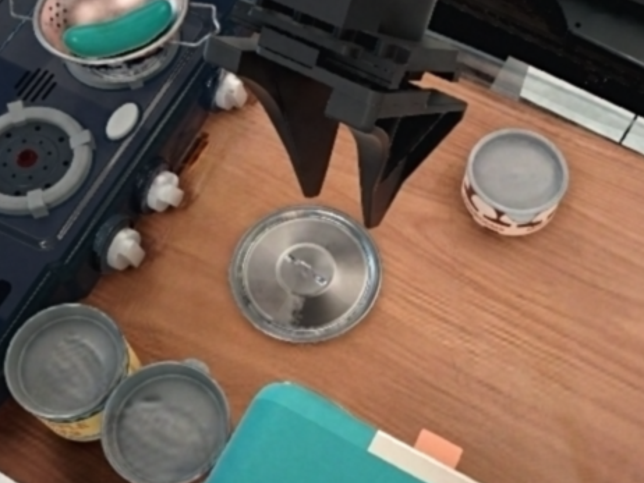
What's the depth of the green toy cucumber at x=94, y=43 in this frame? Report lengths in inches.
=> I'd say 21.1 inches.
What's the depth of the spot at pixel x=233, y=222 in this frame? Report lengths in inches.
=> I'd say 22.4 inches.
What's the depth of the silver lid at x=335, y=274 in this frame? Report lengths in inches.
=> I'd say 21.5 inches.
What's the depth of the spot at pixel x=311, y=142 in this frame? Report lengths in inches.
=> I'd say 16.7 inches.
What's the depth of the mushroom can at x=491, y=217 in this frame? Report lengths in inches.
=> I'd say 21.6 inches.
What's the depth of the stove knob at x=128, y=255 in this frame? Report lengths in inches.
=> I'd say 20.9 inches.
